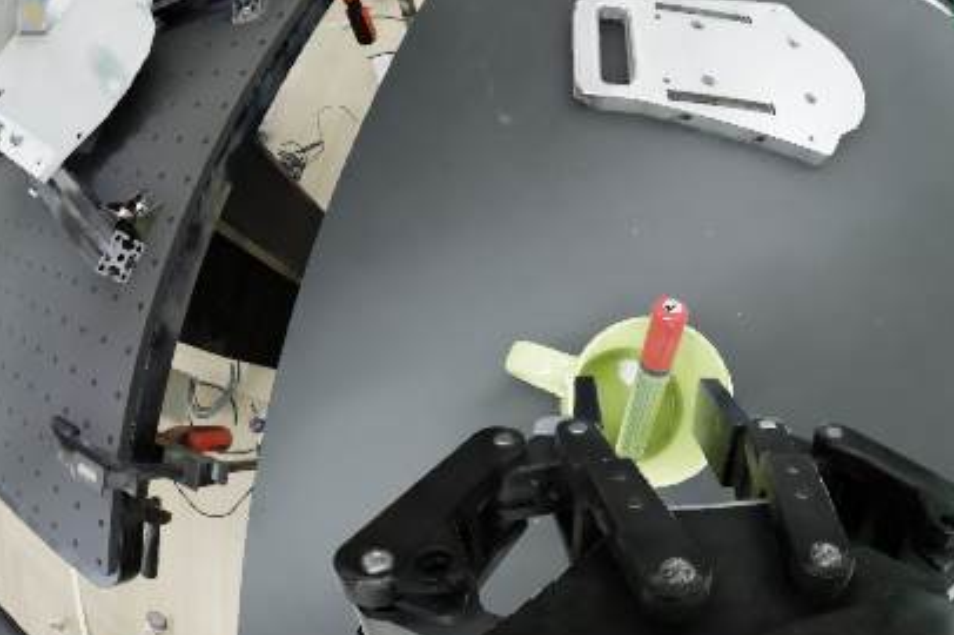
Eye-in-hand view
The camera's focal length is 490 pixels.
If I want the fingers aimed exactly at the silver metal plate near (x=774, y=67), how do I shift them without going forward?
A) 16.8 centimetres to the left / 19.8 centimetres up B) 16.8 centimetres to the right / 19.8 centimetres up C) 16.8 centimetres to the left / 19.8 centimetres down D) 16.8 centimetres to the right / 19.8 centimetres down
-> B) 16.8 centimetres to the right / 19.8 centimetres up
side-to-side offset of the marker near (x=647, y=389) from fingertips
Measure in cm.
-> 1.8 centimetres to the right
Tell me whether the spot at pixel (x=177, y=99) sits left of the fingers.
A) No B) Yes
-> B) Yes
How much do the fingers need to go left or right to get in line with the spot at pixel (x=501, y=297)?
A) 6.8 centimetres to the right B) 6.8 centimetres to the left
-> B) 6.8 centimetres to the left
The silver metal plate near (x=774, y=67) is how far from the camera?
A) 36.4 centimetres B) 68.7 centimetres
-> A) 36.4 centimetres
How far must I push the gripper forward so the fingertips line up with the marker near (x=647, y=389)?
A) 1.8 centimetres B) 0.9 centimetres C) 3.8 centimetres D) 7.9 centimetres
-> D) 7.9 centimetres
Which direction along the image's vertical axis must the gripper shift to point at the spot at pixel (x=177, y=99)?
A) up B) down
-> A) up
